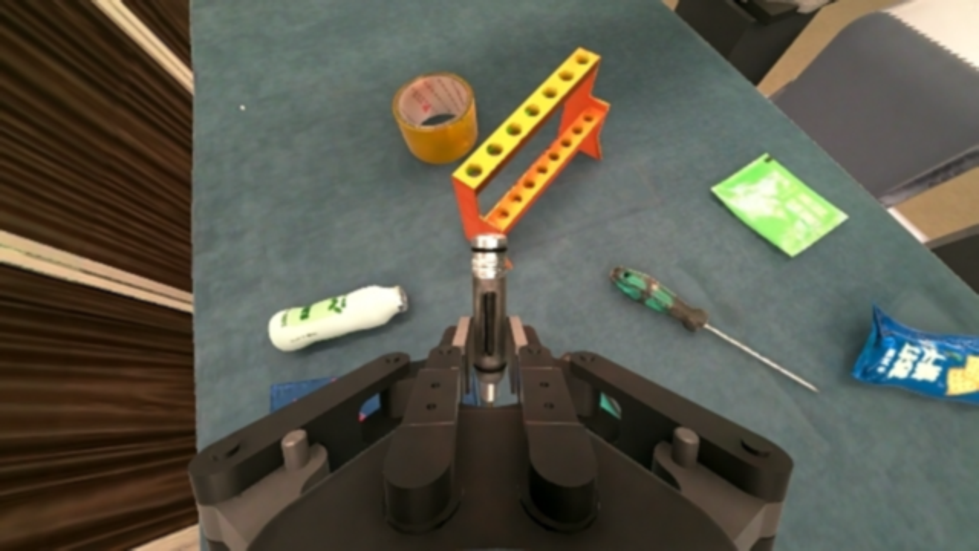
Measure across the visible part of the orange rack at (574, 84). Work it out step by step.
True size ≈ 18.6 cm
Edges: (464, 229), (595, 98)
Apparent size = √((595 - 464)² + (229 - 98)²) = 185 px
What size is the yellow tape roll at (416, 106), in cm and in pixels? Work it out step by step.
True size ≈ 10.0 cm
Edges: (430, 73), (440, 163)
Apparent size = √((440 - 430)² + (163 - 73)²) = 91 px
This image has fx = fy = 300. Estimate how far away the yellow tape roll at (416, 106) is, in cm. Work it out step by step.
Depth = focal length × true size / apparent size = 300 × 10.0 / 91 = 33.0 cm
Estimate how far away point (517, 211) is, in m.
0.259
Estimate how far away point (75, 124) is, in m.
0.559
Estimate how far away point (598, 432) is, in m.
0.097
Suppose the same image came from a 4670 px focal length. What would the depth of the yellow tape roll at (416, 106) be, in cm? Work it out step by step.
Depth = focal length × true size / apparent size = 4670 × 10.0 / 91 = 513.2 cm
